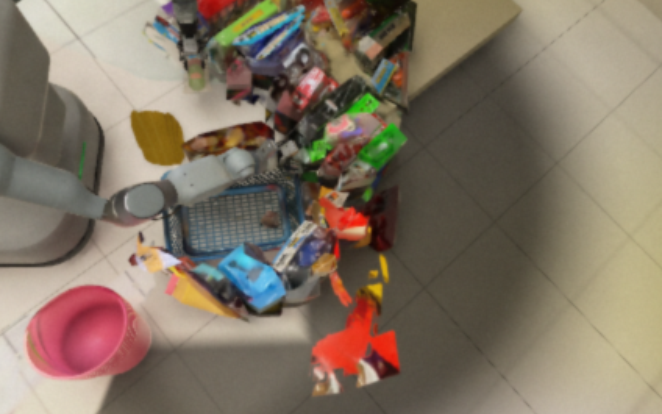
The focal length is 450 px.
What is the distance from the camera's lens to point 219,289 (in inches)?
50.31

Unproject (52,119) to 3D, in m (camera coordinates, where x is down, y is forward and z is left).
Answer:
(-0.220, 1.084, 0.700)

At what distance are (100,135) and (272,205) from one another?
648 mm

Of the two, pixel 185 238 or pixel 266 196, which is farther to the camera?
pixel 266 196

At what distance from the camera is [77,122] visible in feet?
4.464

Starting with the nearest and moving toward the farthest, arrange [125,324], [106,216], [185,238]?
[106,216] < [125,324] < [185,238]

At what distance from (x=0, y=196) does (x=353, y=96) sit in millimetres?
1114

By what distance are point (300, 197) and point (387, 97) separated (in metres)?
0.537

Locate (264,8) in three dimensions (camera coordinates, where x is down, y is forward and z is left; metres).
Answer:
(-0.730, 1.639, 0.246)

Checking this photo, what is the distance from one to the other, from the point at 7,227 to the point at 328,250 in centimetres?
91.9

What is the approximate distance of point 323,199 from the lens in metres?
1.383

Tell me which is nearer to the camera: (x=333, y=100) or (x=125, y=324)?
(x=125, y=324)

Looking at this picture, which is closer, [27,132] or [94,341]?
[27,132]

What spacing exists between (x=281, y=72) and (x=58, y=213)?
849mm

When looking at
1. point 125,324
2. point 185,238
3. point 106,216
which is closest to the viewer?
point 106,216

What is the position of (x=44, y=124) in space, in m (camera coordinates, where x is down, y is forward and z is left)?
(-0.200, 1.042, 0.693)

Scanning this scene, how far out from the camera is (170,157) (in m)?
1.620

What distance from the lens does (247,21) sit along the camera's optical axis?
1.612 meters

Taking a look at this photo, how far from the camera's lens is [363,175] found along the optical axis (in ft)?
4.873

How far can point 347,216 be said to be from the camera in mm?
1354

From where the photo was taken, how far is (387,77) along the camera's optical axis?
1.663 meters

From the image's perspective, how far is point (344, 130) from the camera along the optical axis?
60.42 inches

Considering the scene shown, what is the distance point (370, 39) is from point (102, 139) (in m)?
1.028
